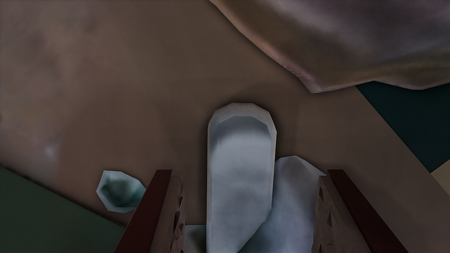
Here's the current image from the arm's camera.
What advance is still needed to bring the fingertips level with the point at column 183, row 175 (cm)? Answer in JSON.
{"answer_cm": 3.4}
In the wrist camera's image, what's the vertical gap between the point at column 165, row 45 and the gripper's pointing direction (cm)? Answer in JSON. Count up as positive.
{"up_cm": 3.3}
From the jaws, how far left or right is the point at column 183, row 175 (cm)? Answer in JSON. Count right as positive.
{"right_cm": -1.8}
